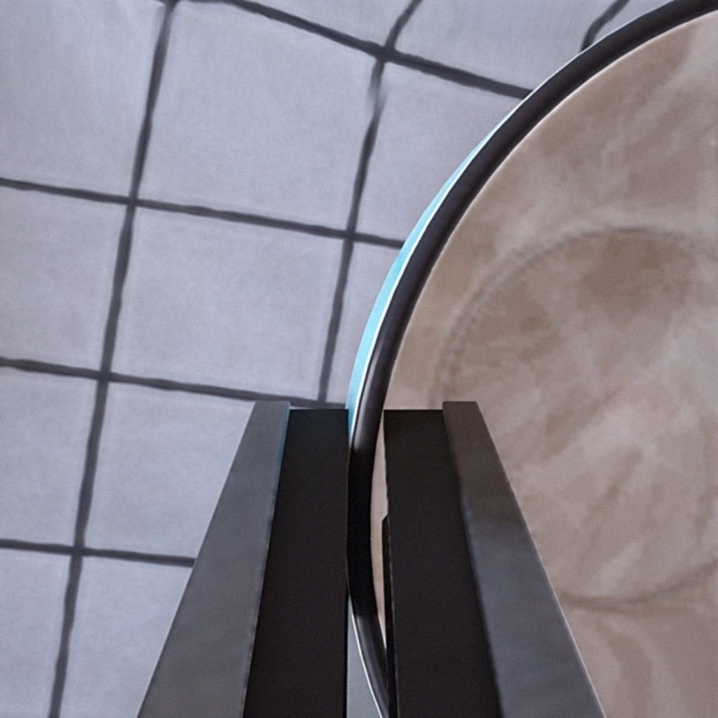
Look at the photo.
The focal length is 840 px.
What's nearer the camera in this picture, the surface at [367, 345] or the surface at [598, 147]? The surface at [367, 345].
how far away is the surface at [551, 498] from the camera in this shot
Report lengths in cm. Approx. 17.2 cm.
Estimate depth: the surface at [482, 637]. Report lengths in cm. Approx. 7.0 cm.
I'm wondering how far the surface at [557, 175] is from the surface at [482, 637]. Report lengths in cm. Approx. 9.8 cm.
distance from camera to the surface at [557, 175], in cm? Approx. 14.8 cm.
